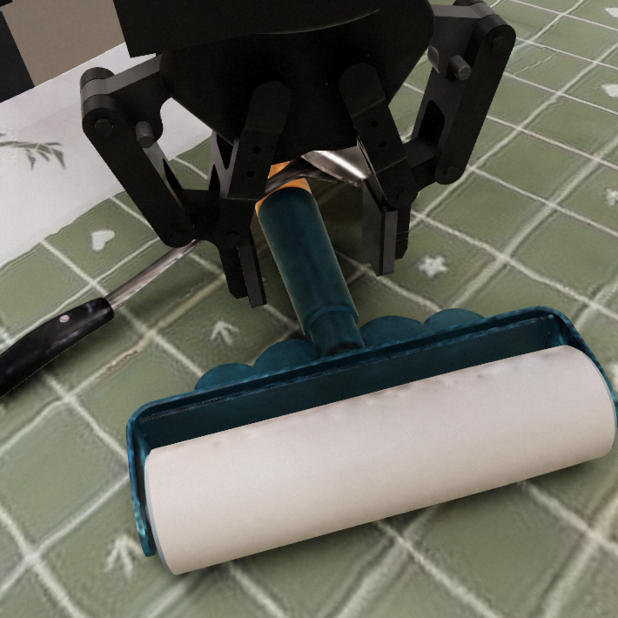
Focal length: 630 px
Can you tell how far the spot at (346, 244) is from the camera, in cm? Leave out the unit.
32.9
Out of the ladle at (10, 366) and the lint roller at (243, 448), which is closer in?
lint roller
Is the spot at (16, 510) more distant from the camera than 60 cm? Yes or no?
no
